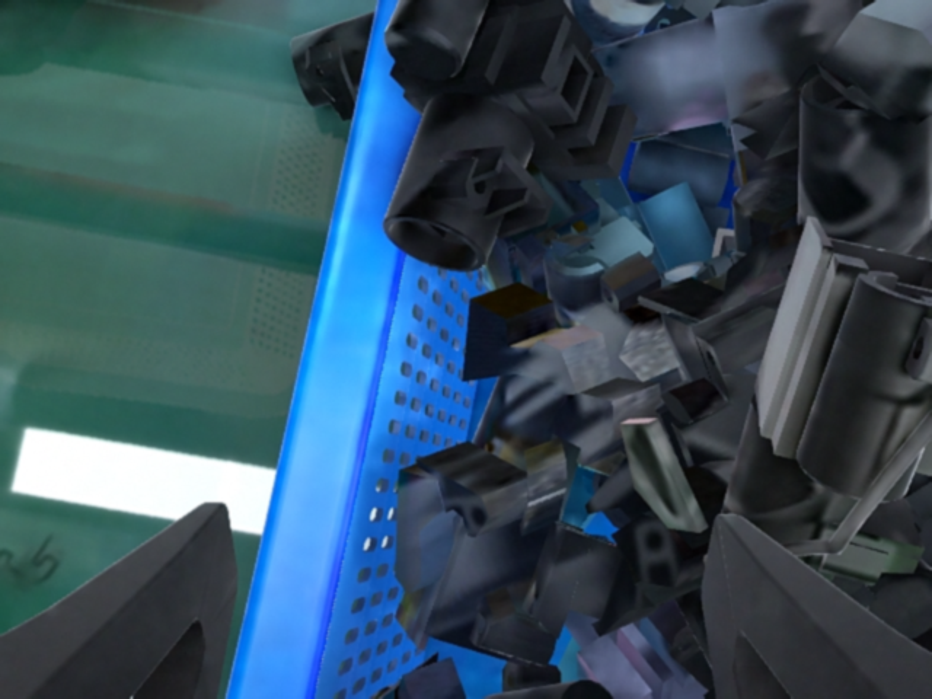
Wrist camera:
Question: In order to align with the spot at (931,398), should the arm translate left or right?
Answer: right

Question: Please give the horizontal and the vertical move that line up the jaws with the spot at (606,546). Give it in mm.
Answer: right 31 millimeters, down 65 millimeters

Question: How far is the black plastic moulding seen at (450,210) displaced vertically from the end effector's aim, in the end effector frame in mm?
Answer: up 7 millimeters

Question: Sighting down the gripper, is the spot at (446,35) within 20 millimeters of that line?
Answer: no

Question: find the forward offset of the black plastic moulding seen at (450,210) from the fingertips along the gripper's axis
Give it in mm.
Answer: about 100 millimeters

